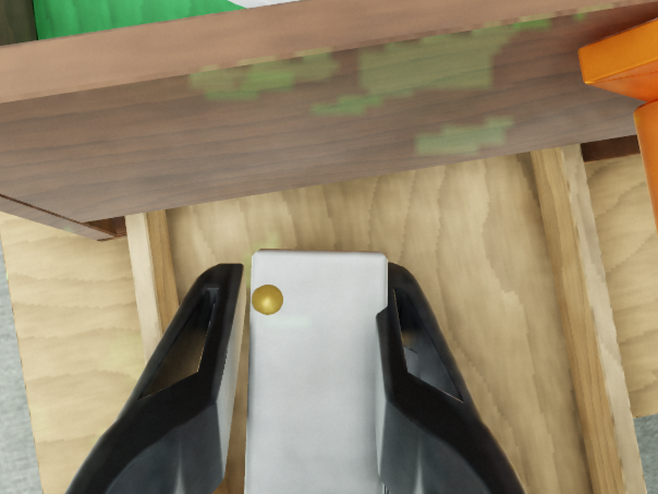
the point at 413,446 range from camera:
72 millimeters.
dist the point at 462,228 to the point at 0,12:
73 millimeters.
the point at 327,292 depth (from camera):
86 millimeters.
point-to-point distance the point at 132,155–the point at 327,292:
28 millimeters.
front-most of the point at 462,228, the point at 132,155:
The point at 132,155.
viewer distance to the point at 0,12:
88 millimeters.
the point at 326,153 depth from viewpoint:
85 millimeters.
